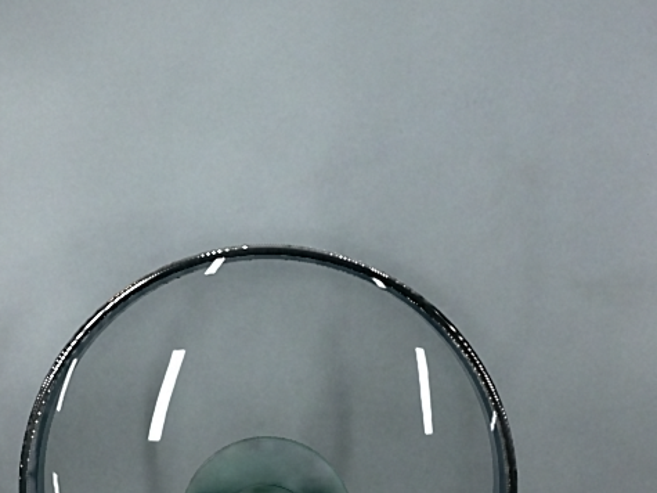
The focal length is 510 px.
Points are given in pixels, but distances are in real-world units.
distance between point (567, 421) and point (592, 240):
7.7 cm
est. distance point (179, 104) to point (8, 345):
12.2 cm
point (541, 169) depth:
22.0 cm
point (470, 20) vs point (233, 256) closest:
Point (233, 256)
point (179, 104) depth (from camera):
20.5 cm
